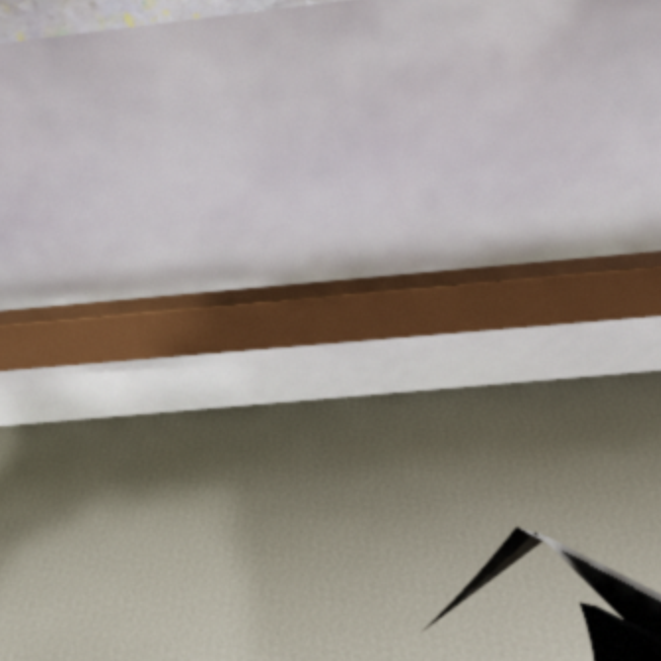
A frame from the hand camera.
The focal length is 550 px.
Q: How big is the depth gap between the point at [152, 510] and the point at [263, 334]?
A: 0.120 m.
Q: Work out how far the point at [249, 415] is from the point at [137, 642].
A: 0.382 m.
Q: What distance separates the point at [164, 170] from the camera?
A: 0.648 m.
